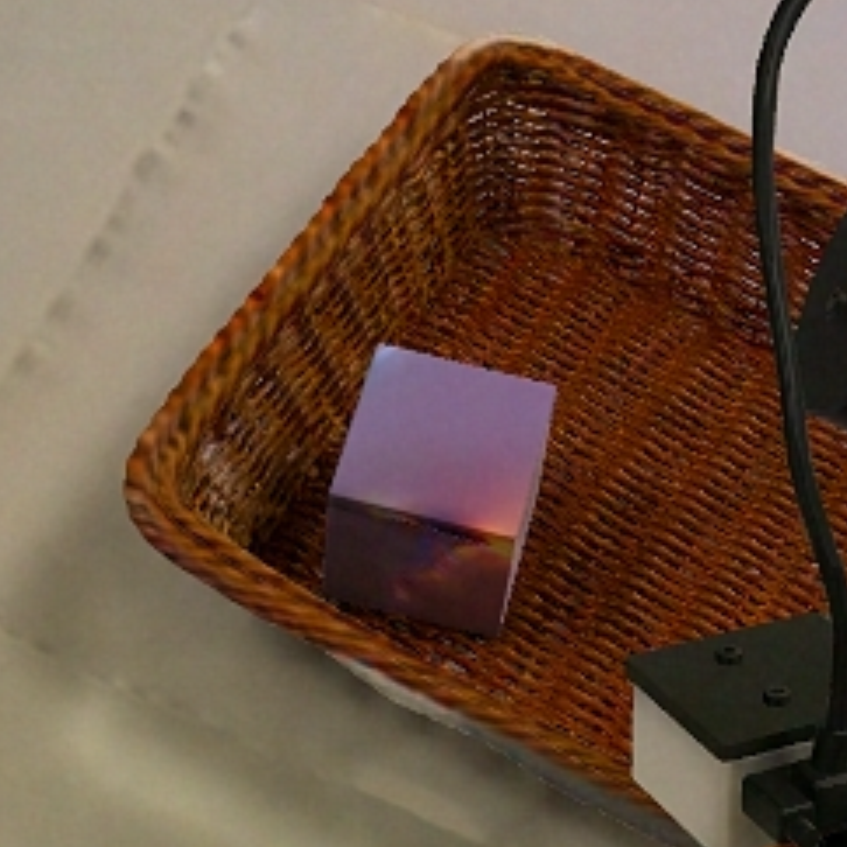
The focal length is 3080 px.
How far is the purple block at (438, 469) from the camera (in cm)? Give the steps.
Actual size ~ 8.1 cm
Opposite edges: (403, 615), (464, 364)
Size in the image = sqrt((464 - 403)**2 + (615 - 364)**2) = 258 px
Distance from the camera = focal length * actual size / size in the image = 3080 * 8.1 / 258 = 96.7 cm
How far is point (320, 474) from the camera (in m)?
0.98
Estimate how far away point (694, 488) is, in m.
1.01
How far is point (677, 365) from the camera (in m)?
1.03
